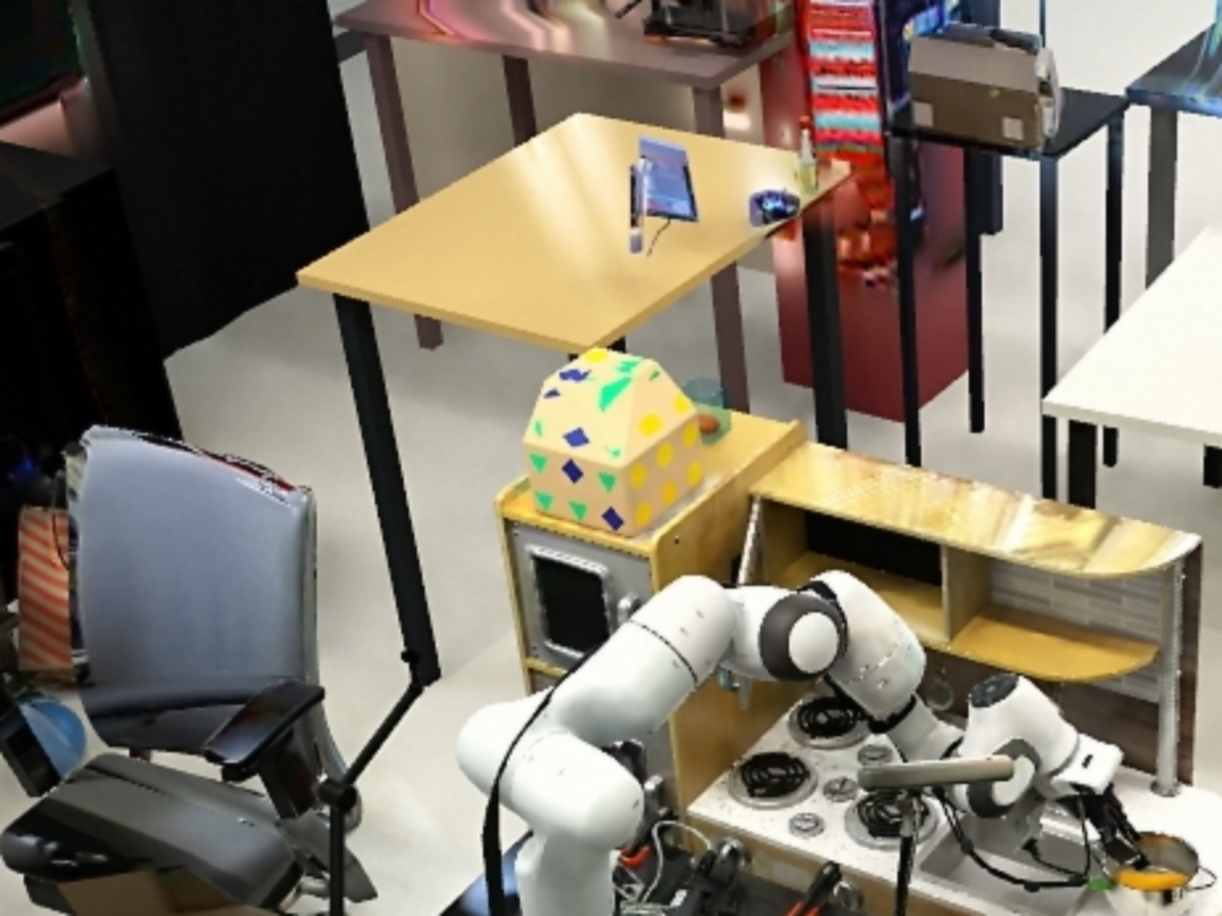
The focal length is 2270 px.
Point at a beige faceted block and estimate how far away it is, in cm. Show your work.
Position in the image: (618, 452)
Edges: (530, 418), (704, 467)
Size in pixels = sqrt((704 - 530)^2 + (467 - 418)^2) = 181 px
Real size ≈ 25.5 cm
Depth = focal length * real size / size in pixels = 2270 * 25.5 / 181 = 319.8 cm
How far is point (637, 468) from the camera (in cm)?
307.5
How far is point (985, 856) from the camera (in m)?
3.290
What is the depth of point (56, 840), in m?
3.518
